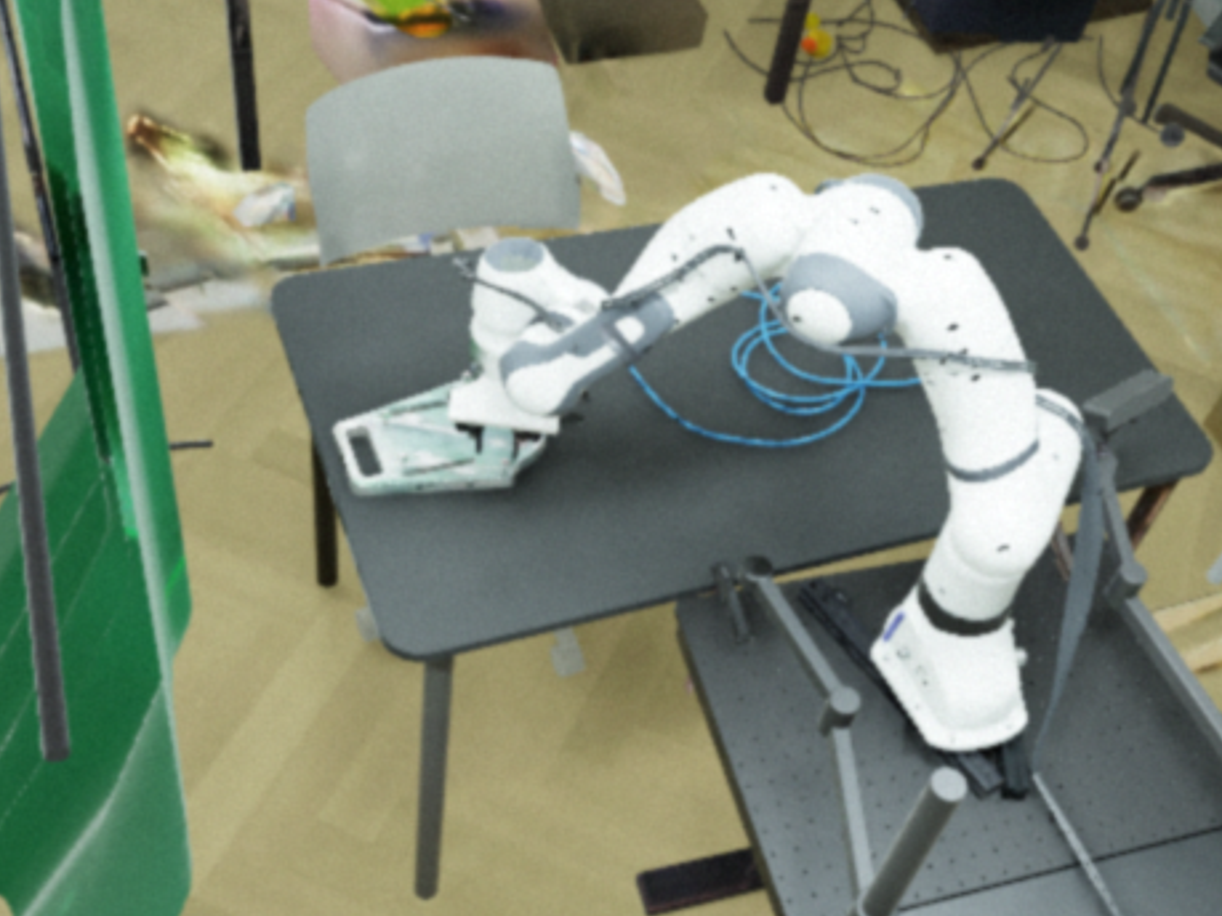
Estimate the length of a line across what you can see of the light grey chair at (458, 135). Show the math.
Physical span ~ 29.0 cm
Opposite edges: (447, 59), (472, 228)
Span in pixels = sqrt((472 - 447)**2 + (228 - 59)**2) = 171 px
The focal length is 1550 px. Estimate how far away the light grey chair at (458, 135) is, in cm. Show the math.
Depth = focal length * physical span / span in pixels = 1550 * 29.0 / 171 = 262.9 cm
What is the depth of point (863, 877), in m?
1.65
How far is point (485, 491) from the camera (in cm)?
209.7
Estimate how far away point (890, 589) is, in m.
2.10
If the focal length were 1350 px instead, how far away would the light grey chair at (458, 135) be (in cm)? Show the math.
Depth = focal length * physical span / span in pixels = 1350 * 29.0 / 171 = 228.9 cm
